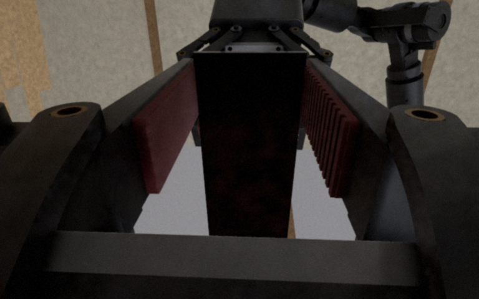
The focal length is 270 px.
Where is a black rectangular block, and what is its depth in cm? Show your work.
Pixel: (229, 106)
Edge pixels: (200, 144), (297, 144)
Size in pixels = 297 − 200 = 97 px
Real size ≈ 4.5 cm
Depth = focal length × real size / size in pixels = 270 × 4.5 / 97 = 12.5 cm
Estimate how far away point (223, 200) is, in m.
0.144
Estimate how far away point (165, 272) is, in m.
0.025
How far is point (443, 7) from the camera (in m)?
0.476
